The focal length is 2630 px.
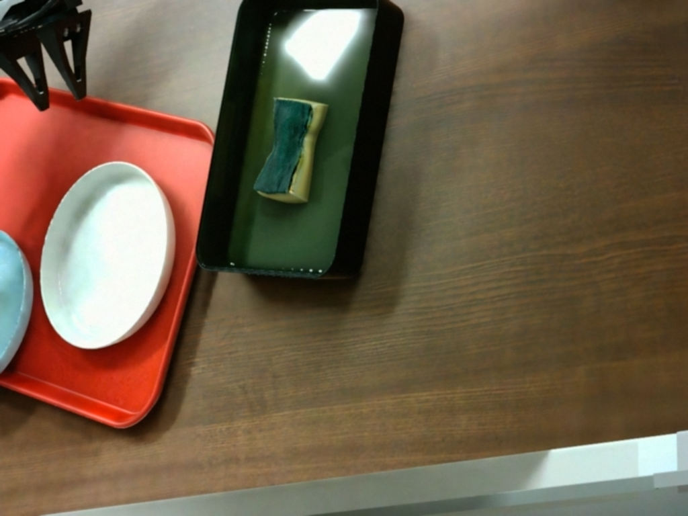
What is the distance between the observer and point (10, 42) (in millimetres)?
2397

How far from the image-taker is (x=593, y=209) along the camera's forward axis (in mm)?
2155

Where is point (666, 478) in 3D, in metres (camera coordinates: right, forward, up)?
(0.192, 1.568, -0.132)

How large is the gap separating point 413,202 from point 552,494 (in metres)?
0.699

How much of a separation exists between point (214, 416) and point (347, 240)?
0.774ft

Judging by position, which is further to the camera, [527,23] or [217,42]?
[217,42]

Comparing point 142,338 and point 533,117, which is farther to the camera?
point 142,338

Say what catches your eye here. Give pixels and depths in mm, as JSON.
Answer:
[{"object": "white plate", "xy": [109, 291], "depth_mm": 2552}]

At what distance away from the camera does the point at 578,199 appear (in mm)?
2168

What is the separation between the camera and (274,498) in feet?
6.016

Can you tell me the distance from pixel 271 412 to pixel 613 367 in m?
0.389

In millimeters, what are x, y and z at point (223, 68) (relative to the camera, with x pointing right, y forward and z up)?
(-115, 2510, 181)

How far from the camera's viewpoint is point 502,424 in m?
2.178

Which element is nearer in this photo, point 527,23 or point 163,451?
point 527,23

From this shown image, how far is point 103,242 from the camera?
2.574 meters

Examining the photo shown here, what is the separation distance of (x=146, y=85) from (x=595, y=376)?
0.667 metres

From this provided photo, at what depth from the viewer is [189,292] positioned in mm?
2481

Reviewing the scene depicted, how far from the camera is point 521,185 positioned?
2216mm
